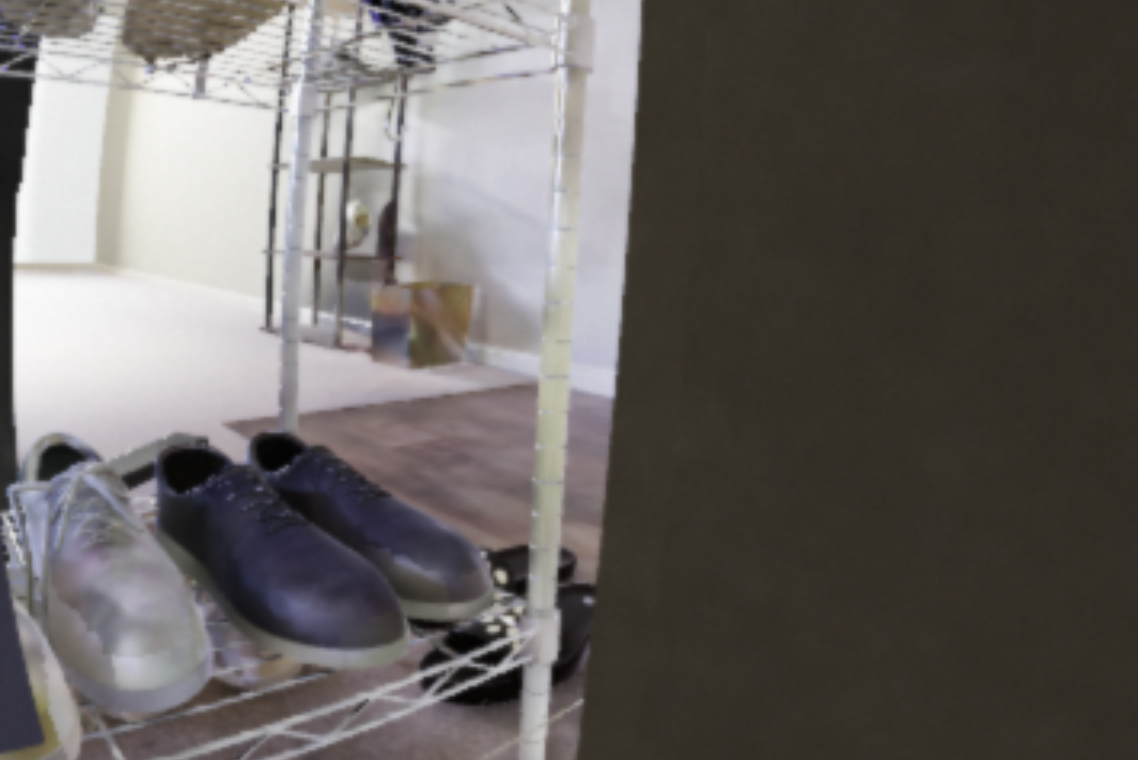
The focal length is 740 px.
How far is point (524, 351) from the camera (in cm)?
246.9
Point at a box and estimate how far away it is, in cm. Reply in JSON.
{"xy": [443, 315], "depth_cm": 248.7}
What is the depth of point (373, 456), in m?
1.418
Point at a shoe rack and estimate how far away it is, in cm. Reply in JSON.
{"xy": [559, 274], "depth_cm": 49.7}
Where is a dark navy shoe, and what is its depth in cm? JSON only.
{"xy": [251, 556], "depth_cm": 45.5}
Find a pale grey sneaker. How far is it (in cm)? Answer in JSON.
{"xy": [123, 639], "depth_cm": 33.1}
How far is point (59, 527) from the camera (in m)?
0.397
